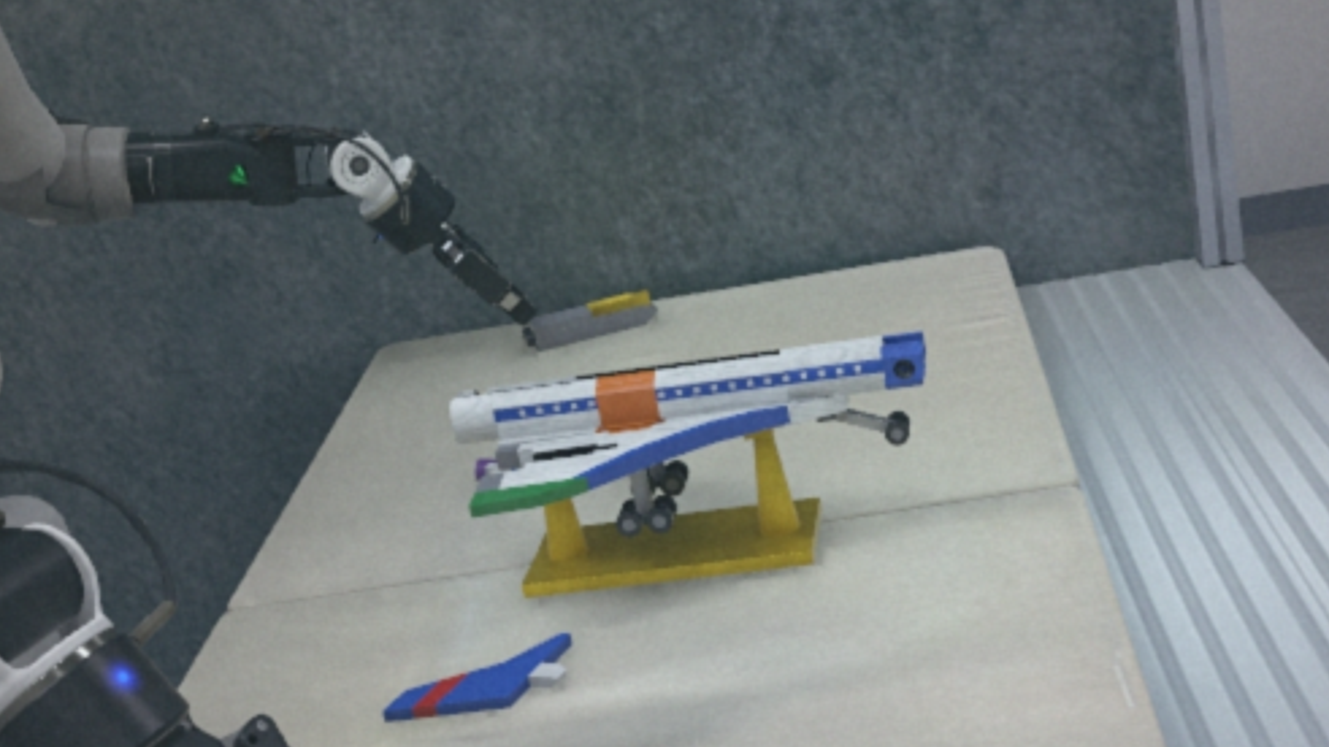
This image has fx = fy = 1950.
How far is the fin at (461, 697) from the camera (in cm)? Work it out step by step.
True span ≈ 9.9 cm
Endpoints: (402, 719), (556, 663)
Apparent span = √((556 − 402)² + (719 − 663)²) = 164 px
Distance from the camera = focal length × true span / apparent span = 1950 × 9.9 / 164 = 117.7 cm
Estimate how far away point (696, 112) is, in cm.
190.5
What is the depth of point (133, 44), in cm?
189.0
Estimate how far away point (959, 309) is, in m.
1.759
